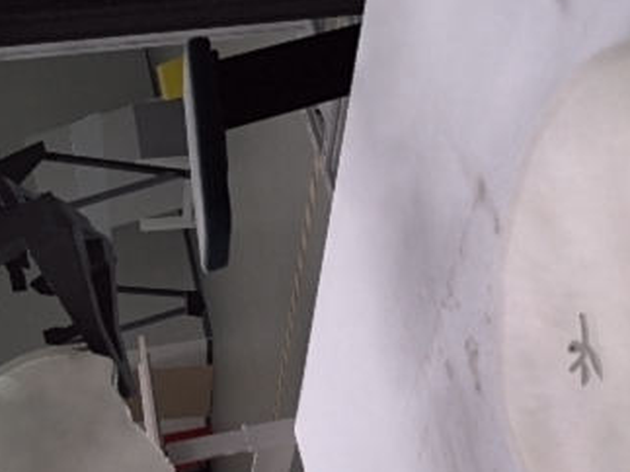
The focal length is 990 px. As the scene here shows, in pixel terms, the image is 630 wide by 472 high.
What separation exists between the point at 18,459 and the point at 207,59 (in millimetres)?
558

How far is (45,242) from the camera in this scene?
0.398m

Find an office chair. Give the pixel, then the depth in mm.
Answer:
(221,108), 827 mm

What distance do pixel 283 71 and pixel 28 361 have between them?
20.41 inches

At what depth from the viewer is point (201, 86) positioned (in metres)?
0.835

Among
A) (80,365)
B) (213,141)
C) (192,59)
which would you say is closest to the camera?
(80,365)

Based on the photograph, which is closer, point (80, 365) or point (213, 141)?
point (80, 365)

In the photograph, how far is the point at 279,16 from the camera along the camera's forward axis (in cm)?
187.9

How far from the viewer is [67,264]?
40.0 cm

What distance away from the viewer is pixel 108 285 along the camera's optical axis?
1.453ft

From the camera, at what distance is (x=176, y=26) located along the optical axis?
72.28 inches

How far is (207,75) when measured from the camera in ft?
2.771

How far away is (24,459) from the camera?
34.9cm

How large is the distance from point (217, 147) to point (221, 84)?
0.074 metres

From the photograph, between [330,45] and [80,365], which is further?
[330,45]

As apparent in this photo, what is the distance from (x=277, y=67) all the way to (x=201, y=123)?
0.319 ft

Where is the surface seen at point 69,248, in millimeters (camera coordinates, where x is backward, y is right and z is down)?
(-399, -98, 5)

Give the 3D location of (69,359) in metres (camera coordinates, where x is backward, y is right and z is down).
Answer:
(-0.381, -0.094, 0.047)
